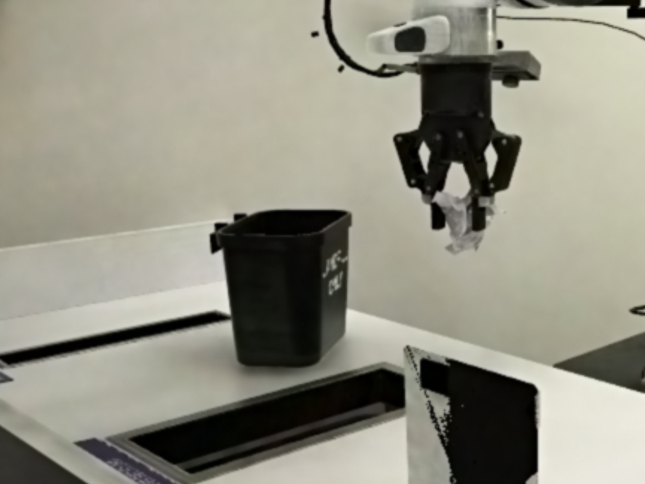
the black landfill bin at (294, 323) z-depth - 1.23 metres
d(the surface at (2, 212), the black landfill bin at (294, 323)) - 0.54 metres
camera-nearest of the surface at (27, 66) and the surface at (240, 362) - the surface at (240, 362)
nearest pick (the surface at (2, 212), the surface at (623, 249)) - the surface at (2, 212)
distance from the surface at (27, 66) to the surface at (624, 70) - 1.34 metres
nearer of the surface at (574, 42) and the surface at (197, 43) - the surface at (197, 43)
